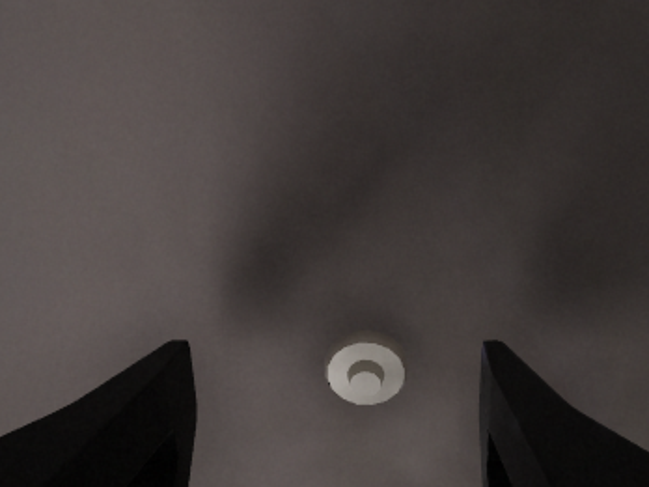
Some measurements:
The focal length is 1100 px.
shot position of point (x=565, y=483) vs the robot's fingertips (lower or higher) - Lower.
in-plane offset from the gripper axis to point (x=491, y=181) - Right by 2.3 cm / up by 2.6 cm.
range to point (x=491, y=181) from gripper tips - 3.7 cm.
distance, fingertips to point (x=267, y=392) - 2.1 cm.
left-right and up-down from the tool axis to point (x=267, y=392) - Left by 1.2 cm / down by 1.2 cm.
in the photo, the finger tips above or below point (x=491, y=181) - Below.
